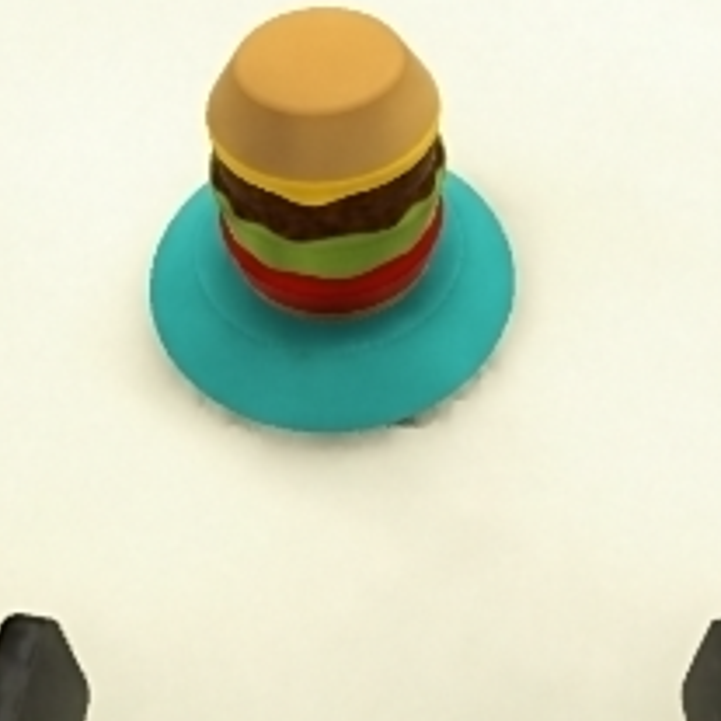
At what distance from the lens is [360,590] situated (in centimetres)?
17.8

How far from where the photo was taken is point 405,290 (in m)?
0.195

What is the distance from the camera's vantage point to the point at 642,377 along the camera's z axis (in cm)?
20.1

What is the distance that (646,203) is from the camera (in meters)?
0.230

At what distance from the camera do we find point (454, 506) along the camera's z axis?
0.613 ft

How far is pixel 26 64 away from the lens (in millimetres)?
274

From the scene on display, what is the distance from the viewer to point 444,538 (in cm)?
18.3

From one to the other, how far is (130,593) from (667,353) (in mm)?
140

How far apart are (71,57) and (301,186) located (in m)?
0.168

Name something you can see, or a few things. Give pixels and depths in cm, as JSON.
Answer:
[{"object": "blue dish", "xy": [221, 360], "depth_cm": 19.8}, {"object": "toy burger", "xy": [350, 137], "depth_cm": 15.2}]

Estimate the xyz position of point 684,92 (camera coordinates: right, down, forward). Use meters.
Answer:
(0.109, -0.086, 0.255)

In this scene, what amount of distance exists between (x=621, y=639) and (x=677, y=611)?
1.4 cm

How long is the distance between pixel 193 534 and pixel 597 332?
0.360 feet

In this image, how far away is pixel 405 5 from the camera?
284mm

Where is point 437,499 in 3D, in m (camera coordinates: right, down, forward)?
(0.017, 0.032, 0.188)
